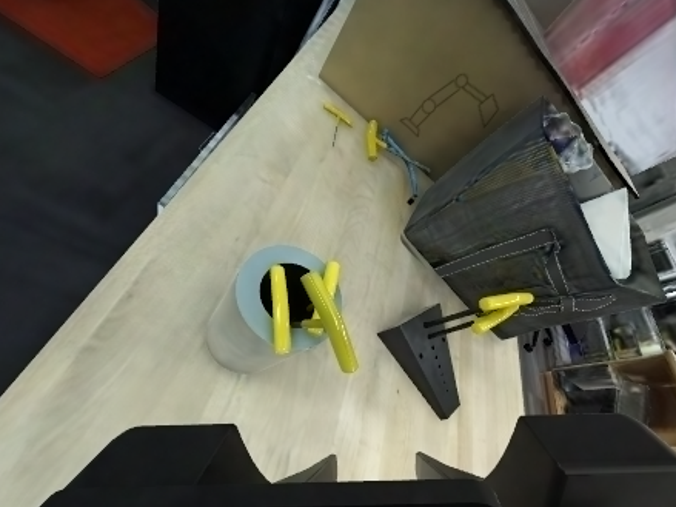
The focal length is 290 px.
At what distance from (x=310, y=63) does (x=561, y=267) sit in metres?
0.70

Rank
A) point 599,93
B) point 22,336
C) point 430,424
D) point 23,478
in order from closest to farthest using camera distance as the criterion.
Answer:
1. point 23,478
2. point 430,424
3. point 599,93
4. point 22,336

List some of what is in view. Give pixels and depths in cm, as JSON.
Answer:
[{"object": "black stand", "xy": [427, 355], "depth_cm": 46.8}, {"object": "yellow handled hex key", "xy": [282, 307], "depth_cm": 23.7}, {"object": "dark grey fabric bag", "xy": [485, 242], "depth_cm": 52.2}]

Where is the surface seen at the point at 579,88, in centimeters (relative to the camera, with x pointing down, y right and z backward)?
(-37.1, 57.1, -66.0)

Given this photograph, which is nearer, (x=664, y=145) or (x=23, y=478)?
(x=23, y=478)

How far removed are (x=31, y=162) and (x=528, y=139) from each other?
1.55m

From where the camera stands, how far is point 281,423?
344 millimetres

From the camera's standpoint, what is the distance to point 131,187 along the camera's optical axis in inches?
51.84

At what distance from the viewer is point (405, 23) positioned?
24.37 inches

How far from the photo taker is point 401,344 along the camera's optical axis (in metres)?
0.46

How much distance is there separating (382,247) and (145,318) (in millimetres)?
409

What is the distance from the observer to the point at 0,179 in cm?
112.3

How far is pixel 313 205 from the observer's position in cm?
54.7

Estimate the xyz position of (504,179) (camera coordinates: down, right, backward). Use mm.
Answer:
(-117, 287, -471)

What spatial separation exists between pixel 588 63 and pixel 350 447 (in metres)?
0.91

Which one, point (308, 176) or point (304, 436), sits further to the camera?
point (308, 176)

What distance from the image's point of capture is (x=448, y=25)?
0.59 meters

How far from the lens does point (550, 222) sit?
0.42 metres
